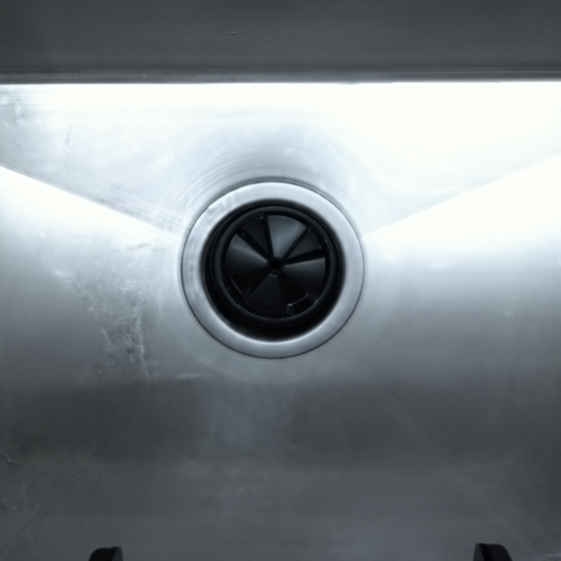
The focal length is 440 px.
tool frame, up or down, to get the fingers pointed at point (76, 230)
Up
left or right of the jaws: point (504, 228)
Right
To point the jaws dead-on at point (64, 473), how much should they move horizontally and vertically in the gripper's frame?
Left by 15.5 cm, down by 10.7 cm
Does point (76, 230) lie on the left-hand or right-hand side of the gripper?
Left
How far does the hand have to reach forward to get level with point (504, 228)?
Approximately 15.7 cm
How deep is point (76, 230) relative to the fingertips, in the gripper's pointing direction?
Approximately 15.7 cm
